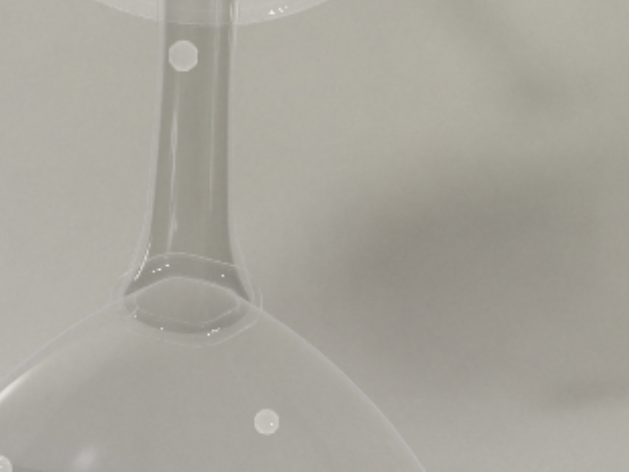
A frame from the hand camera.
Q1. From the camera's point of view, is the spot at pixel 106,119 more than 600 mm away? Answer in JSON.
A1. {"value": false}

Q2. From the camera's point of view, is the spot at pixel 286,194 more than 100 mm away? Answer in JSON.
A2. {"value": true}

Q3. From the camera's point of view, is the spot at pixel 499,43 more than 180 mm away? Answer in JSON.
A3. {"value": true}

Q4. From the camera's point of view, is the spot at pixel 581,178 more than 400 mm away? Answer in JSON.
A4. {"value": false}

